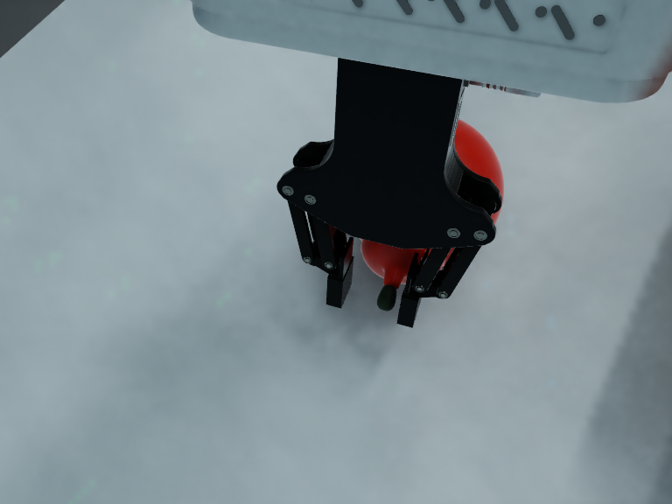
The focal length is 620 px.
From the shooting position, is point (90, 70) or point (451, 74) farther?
point (90, 70)

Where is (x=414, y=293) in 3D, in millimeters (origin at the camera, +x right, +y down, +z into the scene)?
(36, 19, 284)

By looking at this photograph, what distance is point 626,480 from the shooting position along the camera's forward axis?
298mm

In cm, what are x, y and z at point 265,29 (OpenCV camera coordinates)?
(-1.3, -4.1, 11.3)

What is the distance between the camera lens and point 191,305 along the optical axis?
0.36 meters

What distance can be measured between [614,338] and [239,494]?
0.689ft

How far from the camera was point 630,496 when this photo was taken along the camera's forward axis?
0.29 m

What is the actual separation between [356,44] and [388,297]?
0.20 metres

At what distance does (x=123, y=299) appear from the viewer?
360 millimetres

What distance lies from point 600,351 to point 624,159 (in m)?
0.13

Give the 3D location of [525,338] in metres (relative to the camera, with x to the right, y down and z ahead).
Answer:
(0.101, 0.046, 0.336)

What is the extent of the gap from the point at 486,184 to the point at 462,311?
113 millimetres

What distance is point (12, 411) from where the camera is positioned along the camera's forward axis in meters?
0.33

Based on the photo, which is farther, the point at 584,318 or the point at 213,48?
the point at 213,48

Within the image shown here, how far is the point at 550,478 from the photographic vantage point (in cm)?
30.0

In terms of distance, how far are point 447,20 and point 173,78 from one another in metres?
0.39

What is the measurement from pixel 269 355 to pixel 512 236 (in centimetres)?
15.7

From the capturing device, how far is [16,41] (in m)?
1.63

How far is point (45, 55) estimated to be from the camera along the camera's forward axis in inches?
18.65

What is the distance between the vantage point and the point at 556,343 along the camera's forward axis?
0.33 m

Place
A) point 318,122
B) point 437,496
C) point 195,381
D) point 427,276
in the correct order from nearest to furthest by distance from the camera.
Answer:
point 427,276
point 437,496
point 195,381
point 318,122

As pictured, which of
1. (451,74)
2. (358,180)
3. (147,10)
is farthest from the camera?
(147,10)
